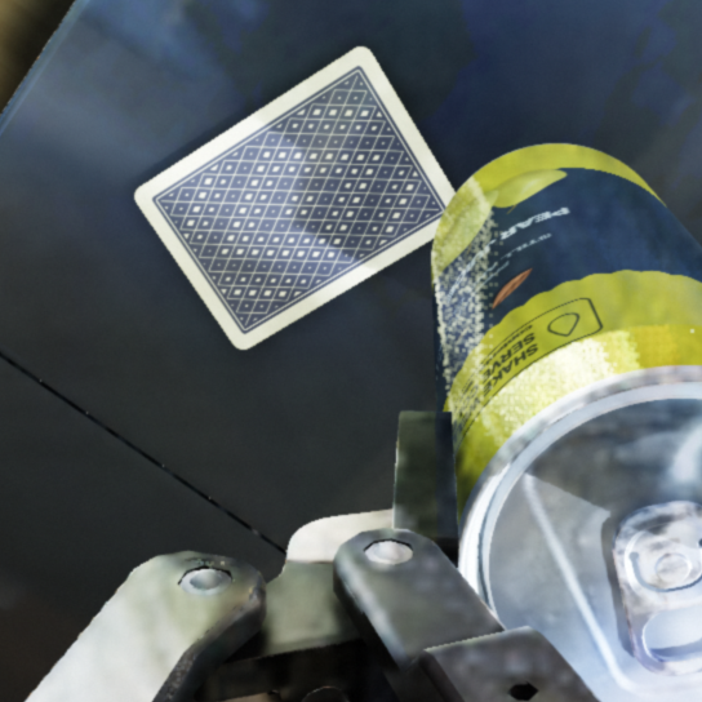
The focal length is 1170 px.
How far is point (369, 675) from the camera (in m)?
0.118
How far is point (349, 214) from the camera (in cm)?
37.2
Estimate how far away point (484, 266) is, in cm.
20.1
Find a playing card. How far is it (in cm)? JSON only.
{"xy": [321, 161], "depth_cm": 36.7}
